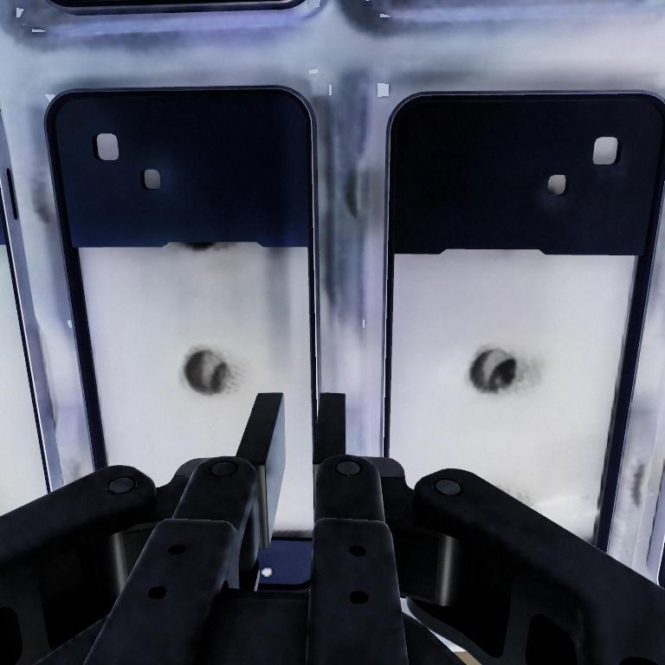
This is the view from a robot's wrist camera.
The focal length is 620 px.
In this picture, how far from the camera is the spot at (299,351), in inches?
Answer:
7.7 in
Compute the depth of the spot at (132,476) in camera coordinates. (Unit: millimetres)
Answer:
115 mm
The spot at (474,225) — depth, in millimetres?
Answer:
176 mm
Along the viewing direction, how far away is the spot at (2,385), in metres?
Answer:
0.205 m
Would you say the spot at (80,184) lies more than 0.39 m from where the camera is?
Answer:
nope
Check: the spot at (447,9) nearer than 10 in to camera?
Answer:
yep
